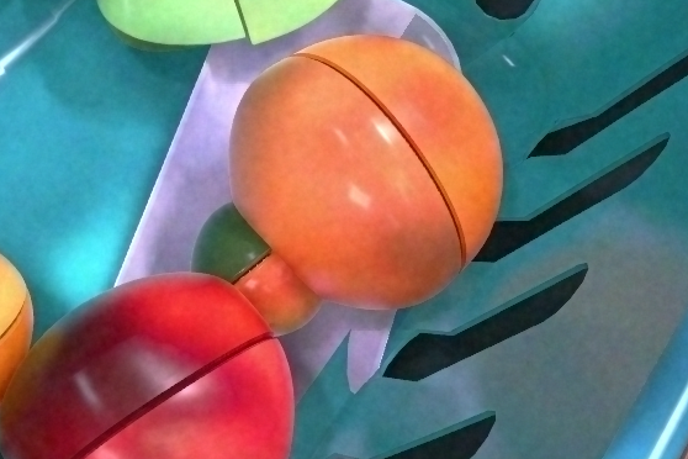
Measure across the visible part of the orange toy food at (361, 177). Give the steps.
True size ≈ 5.6 cm
Opposite edges: (321, 305), (405, 39)
Size in the image = √((405 - 321)² + (305 - 39)²) = 279 px
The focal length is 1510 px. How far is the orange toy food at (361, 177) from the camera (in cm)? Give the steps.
Distance = focal length · true size / size in the image = 1510 · 5.6 / 279 = 30.3 cm
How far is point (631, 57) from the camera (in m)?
0.33
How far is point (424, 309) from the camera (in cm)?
32.1
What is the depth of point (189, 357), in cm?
26.4
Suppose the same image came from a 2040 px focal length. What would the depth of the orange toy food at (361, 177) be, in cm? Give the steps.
Distance = focal length · true size / size in the image = 2040 · 5.6 / 279 = 40.9 cm
